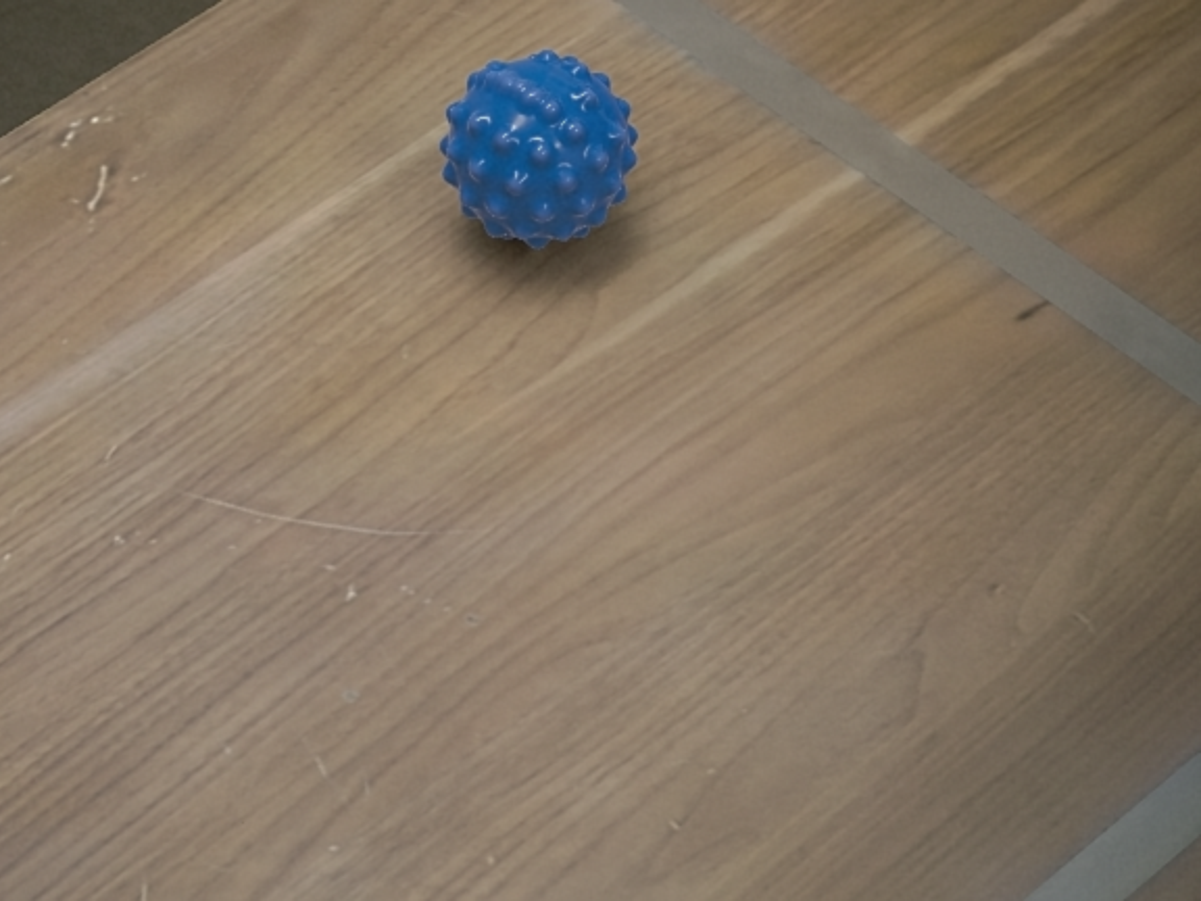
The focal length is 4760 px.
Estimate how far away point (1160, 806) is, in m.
1.346
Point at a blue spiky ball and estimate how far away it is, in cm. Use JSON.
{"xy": [513, 147], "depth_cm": 146.9}
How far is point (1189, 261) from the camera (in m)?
1.495
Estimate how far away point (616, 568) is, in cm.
141.6
